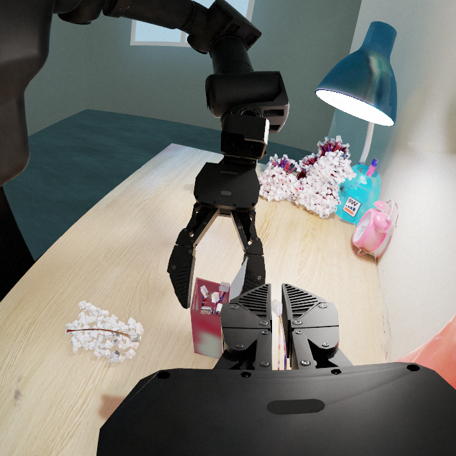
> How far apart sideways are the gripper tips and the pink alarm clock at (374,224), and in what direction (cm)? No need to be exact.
right 19 centimeters
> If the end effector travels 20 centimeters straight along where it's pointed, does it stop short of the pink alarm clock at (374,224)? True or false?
true
